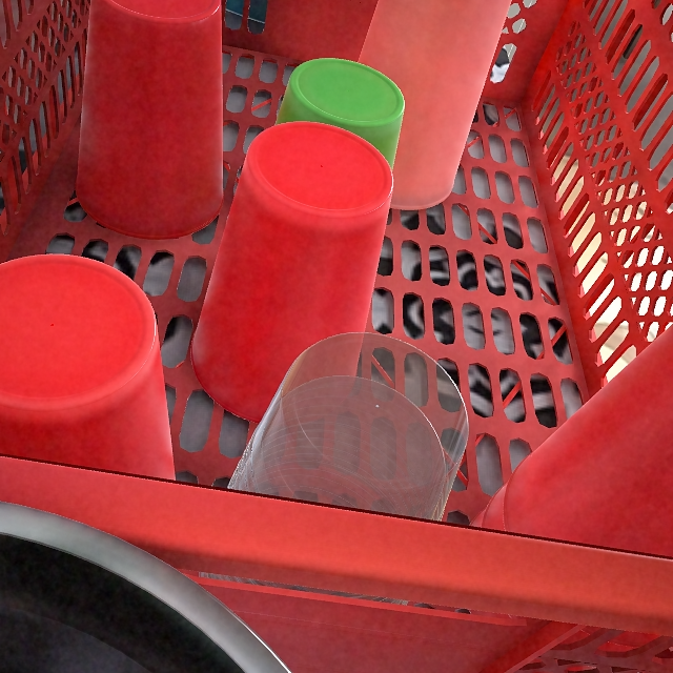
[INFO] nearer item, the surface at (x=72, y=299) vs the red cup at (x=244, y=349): the surface at (x=72, y=299)
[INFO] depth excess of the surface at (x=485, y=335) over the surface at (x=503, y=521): 0.11 m
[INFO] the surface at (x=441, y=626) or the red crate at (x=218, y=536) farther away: the surface at (x=441, y=626)
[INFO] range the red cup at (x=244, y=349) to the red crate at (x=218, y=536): 0.16 m
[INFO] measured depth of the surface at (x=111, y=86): 0.31 m
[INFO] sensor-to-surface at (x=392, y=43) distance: 0.37 m
